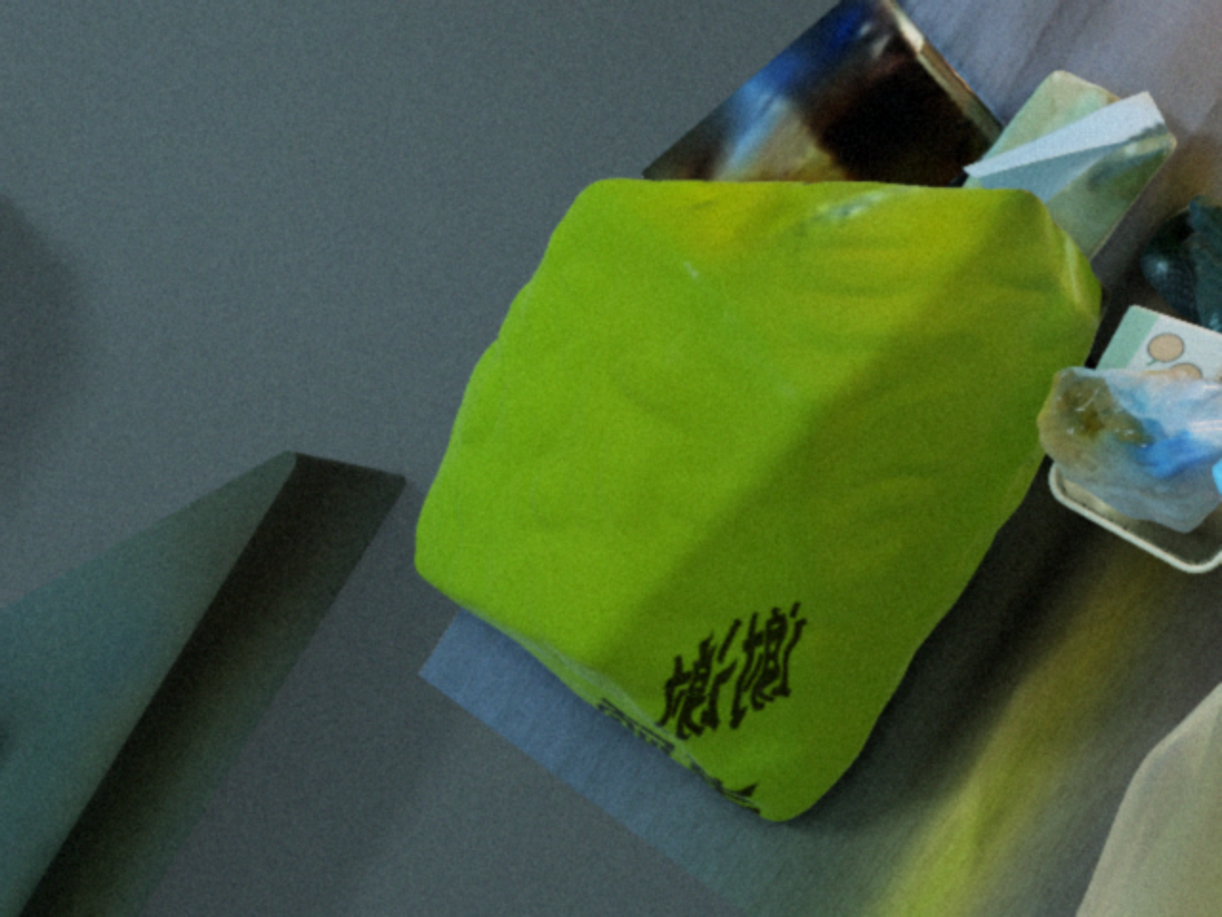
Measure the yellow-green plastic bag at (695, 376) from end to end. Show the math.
Physical span ≈ 32.6 cm
Endpoints: (534, 272), (980, 561)
Span in pixels = √((980 − 534)² + (561 − 272)²) = 531 px
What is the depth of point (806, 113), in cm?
133.2
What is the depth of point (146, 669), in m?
1.946
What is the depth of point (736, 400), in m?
1.117
